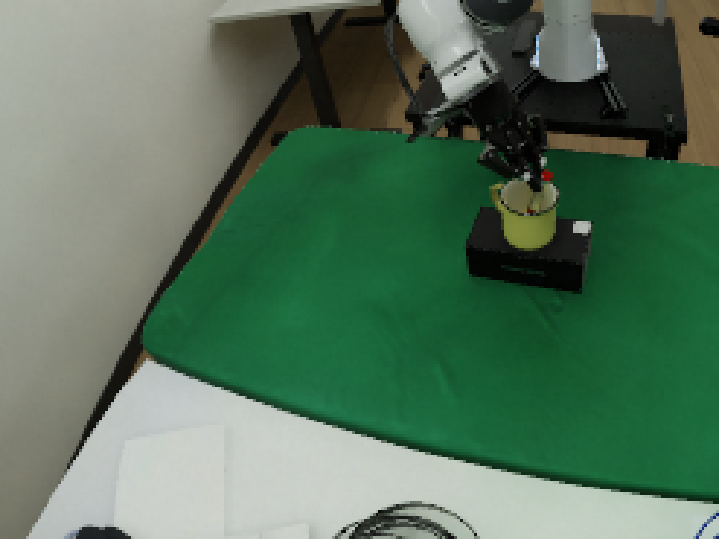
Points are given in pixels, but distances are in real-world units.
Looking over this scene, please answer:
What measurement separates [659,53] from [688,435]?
1.03 metres

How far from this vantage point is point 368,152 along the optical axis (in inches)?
50.68

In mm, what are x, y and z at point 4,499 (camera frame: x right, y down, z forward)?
(-1051, 701, 1362)

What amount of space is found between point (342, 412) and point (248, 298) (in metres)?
0.32

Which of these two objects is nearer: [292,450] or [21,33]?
[292,450]

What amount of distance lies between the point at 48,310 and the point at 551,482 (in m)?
1.49

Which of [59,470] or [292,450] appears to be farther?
[59,470]

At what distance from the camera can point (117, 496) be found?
0.84m

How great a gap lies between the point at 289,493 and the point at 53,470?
3.933ft

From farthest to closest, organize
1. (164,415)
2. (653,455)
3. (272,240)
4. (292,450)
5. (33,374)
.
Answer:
(33,374) > (272,240) > (164,415) > (292,450) > (653,455)

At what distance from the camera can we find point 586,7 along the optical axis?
1.04m

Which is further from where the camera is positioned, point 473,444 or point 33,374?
point 33,374

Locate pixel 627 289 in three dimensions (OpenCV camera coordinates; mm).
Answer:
(445, 43, 873)

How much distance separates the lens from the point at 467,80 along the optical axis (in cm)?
69.8

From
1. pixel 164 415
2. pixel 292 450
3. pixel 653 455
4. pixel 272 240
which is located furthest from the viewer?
pixel 272 240

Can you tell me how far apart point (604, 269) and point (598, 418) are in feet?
0.94

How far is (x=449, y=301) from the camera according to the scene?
954 millimetres

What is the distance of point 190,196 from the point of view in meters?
2.25

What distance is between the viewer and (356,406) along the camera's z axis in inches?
33.79

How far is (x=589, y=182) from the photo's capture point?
3.474ft

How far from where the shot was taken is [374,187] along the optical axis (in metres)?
1.20

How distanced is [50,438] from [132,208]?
0.84 meters

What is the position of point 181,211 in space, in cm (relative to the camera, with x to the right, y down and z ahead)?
(-71.9, -22.0, 220.3)
